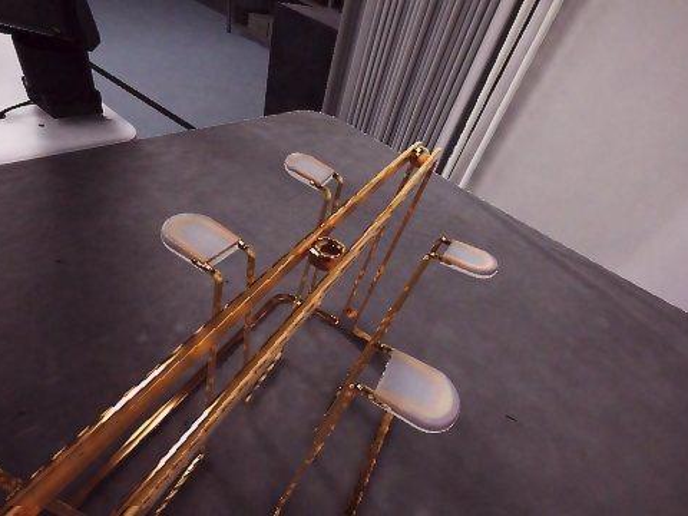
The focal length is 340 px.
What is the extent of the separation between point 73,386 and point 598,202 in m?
1.273

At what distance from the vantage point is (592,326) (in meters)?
0.387

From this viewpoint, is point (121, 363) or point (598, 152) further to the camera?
point (598, 152)

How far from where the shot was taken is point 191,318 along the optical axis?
0.268 metres

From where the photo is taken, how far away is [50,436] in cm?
19.5

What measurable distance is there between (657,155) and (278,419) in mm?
1187

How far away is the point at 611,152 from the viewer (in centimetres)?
95.2

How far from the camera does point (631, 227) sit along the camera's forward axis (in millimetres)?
1001

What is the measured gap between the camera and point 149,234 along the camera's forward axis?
320 millimetres

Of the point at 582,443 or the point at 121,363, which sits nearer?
the point at 121,363

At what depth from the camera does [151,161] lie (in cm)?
40.3

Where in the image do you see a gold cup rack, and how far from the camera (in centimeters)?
[420,406], 10.1 centimeters

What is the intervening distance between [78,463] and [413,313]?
0.300m

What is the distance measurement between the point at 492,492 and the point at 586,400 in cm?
14.7

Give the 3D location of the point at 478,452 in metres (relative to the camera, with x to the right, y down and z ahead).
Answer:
(0.098, 0.141, 0.245)

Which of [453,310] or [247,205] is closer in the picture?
[453,310]

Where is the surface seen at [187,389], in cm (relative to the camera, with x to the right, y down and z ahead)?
(-10.0, 8.5, 22.6)

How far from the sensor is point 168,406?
0.709 ft
